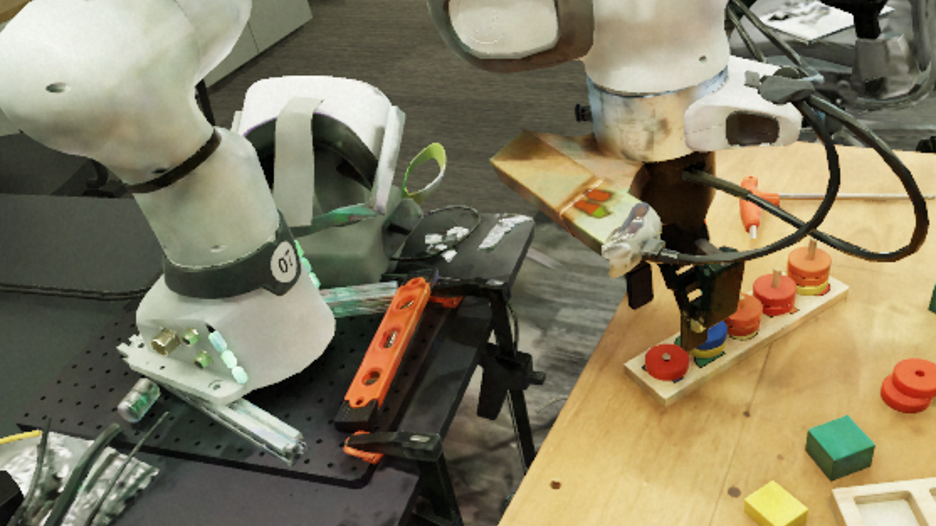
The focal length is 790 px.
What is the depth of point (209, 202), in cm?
67.3
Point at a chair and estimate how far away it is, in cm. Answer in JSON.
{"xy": [889, 81], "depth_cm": 188.2}
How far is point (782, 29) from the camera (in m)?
2.122
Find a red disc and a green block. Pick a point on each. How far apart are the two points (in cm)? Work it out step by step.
Red disc: pixel (679, 360), depth: about 65.2 cm
Green block: pixel (824, 441), depth: about 56.7 cm
Difference across the image: about 9.9 cm
Depth difference = 65.2 - 56.7 = 8.5 cm
Total distance = sqrt(difference across the image^2 + depth difference^2) = sqrt(9.9^2 + 8.5^2) = 13.0 cm
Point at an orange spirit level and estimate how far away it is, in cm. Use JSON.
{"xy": [362, 414], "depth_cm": 75.2}
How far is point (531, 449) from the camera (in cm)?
103.2
